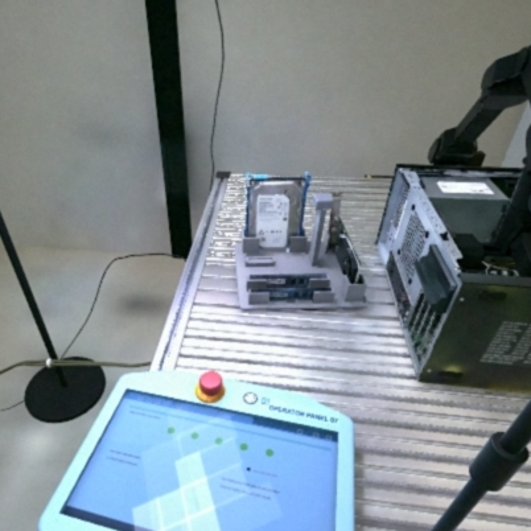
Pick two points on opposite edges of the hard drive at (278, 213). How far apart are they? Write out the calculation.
Real size ≈ 14.2 cm
Edge pixels: (278, 177), (278, 248)
Apparent size = 248 − 177 = 71 px
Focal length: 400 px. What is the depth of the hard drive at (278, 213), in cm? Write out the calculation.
Depth = focal length × real size ÷ apparent size = 400 × 14.2 ÷ 71 = 80.0 cm
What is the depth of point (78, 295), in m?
1.99
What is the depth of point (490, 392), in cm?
53.3
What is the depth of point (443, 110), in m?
1.62
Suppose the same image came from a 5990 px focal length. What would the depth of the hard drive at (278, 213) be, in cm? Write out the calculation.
Depth = focal length × real size ÷ apparent size = 5990 × 14.2 ÷ 71 = 1198.0 cm
